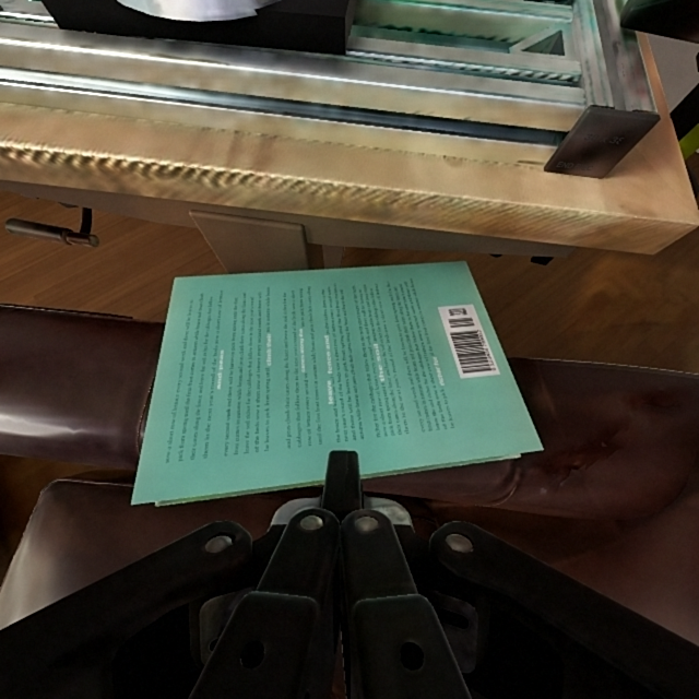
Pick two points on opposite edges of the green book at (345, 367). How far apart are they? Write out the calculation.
Physical size ~ 23.5 cm
Opposite edges: (151, 393), (501, 348)
Size in pixels = sqrt((501 - 151)**2 + (393 - 348)**2) = 353 px
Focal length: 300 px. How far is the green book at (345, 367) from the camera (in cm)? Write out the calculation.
Depth = focal length * physical size / size in pixels = 300 * 23.5 / 353 = 20.0 cm
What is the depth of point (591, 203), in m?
0.187
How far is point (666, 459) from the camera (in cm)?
20.9
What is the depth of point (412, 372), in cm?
20.5
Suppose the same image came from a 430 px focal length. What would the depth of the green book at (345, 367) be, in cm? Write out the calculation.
Depth = focal length * physical size / size in pixels = 430 * 23.5 / 353 = 28.6 cm
